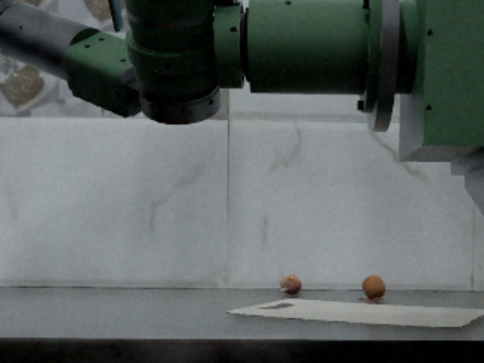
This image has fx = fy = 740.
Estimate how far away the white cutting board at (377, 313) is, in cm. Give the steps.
Real size ≈ 30.9 cm
Edges: (249, 306), (474, 319)
Size in the image = √((474 - 249)² + (319 - 306)²) = 225 px
Distance from the camera = focal length · real size / size in the image = 740 · 30.9 / 225 = 101.6 cm
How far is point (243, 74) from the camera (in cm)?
73.3
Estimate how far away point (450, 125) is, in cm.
66.6
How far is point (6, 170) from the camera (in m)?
1.314
